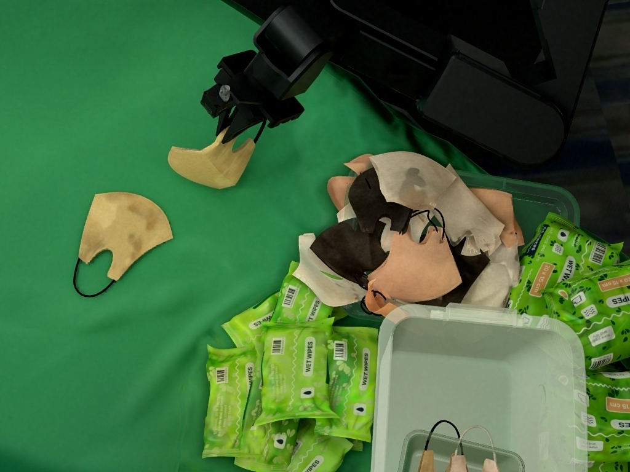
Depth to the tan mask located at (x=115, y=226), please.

1.38 meters

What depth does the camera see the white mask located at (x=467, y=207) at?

1.41 meters

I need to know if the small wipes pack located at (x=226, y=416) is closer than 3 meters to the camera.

Yep

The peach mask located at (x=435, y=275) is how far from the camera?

1.35 meters

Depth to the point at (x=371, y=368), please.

1.29 meters

